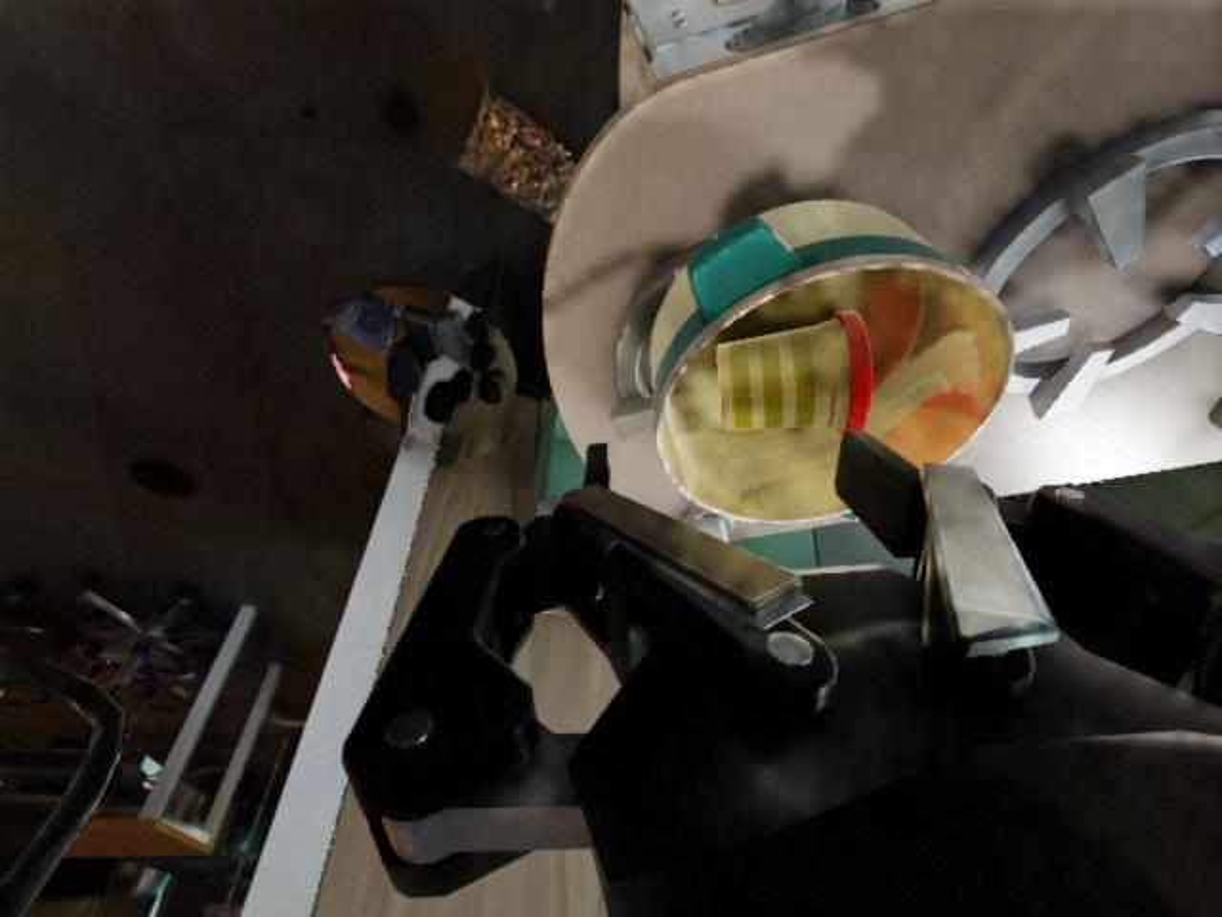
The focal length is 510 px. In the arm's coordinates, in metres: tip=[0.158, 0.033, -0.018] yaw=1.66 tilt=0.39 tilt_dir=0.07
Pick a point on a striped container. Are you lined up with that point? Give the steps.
Striped container: pixel (779, 388)
Where the gripper would land: (686, 322)
Gap right in the picture ~ 0.032 m
Gap up in the picture ~ -0.009 m
Picture right, in the arm's axes = (cos(yaw), sin(yaw)) = (cos(1.66), sin(1.66)) = (-0.089, 0.996)
Picture up, in the arm's axes = (-sin(yaw), cos(yaw)) = (-0.996, -0.089)
Move = gap right * picture right + gap up * picture up = 0.032 * (-0.089, 0.996) + (-0.009) * (-0.996, -0.089) = (0.006, 0.033) m
Goal = tip + move = (0.158, 0.033) + (0.006, 0.033) = (0.164, 0.066) m
Distance to move = sqrt(0.006**2 + 0.033**2) = 0.034 m
Lined up (within 0.02 m)? 0.034 >= 0.02, so no
